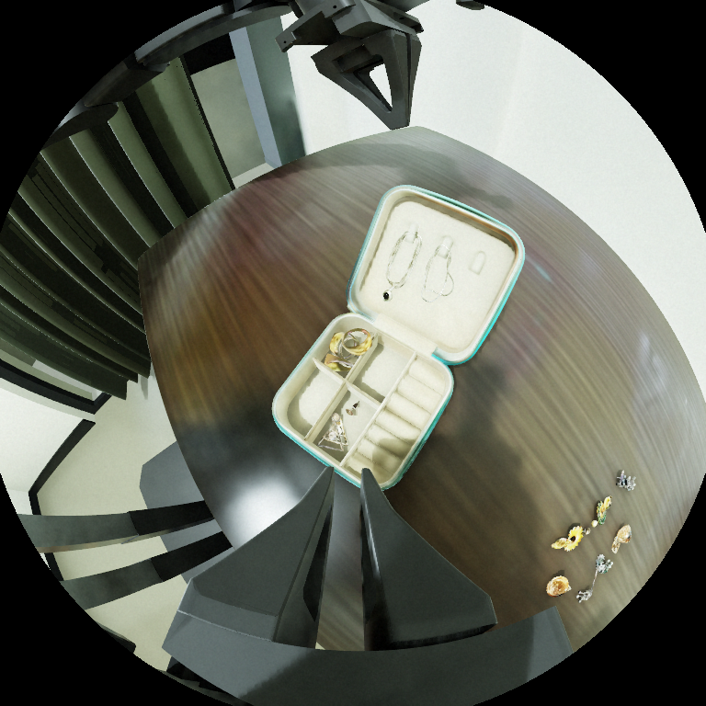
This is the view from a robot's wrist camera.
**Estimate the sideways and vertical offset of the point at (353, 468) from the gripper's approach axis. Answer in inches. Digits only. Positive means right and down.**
0.1, 1.3

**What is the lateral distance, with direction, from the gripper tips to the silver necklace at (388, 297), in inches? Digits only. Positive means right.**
1.0

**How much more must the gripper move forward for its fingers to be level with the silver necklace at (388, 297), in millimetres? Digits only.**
106

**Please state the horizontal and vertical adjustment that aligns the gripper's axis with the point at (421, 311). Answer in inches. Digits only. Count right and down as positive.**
1.9, -2.1

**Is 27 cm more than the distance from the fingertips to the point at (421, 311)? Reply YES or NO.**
YES.

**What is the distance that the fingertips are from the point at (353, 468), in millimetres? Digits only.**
52

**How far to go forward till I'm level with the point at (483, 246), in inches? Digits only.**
3.1

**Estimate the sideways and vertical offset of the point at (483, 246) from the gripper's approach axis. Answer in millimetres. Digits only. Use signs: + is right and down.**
85, -102

